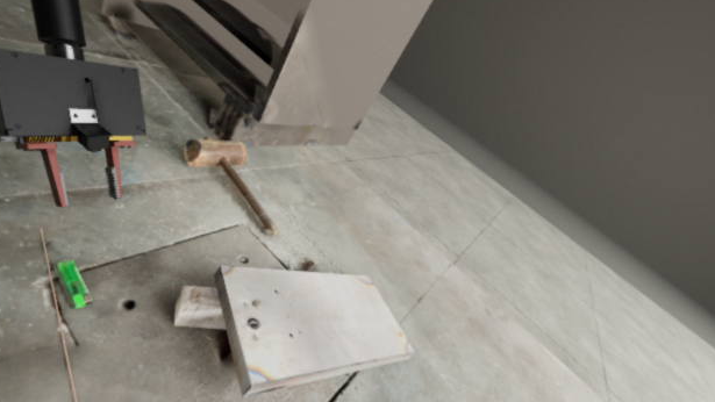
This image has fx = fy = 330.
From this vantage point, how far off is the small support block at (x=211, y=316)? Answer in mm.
520 mm

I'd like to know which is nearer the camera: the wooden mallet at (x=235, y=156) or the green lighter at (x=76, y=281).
the green lighter

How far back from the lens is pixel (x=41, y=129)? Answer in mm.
365 mm

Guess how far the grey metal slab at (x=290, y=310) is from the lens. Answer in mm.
565 mm

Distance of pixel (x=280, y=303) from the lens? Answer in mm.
564 mm

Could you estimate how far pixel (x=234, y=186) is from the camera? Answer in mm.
832 mm

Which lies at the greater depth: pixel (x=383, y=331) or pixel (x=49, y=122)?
pixel (x=383, y=331)

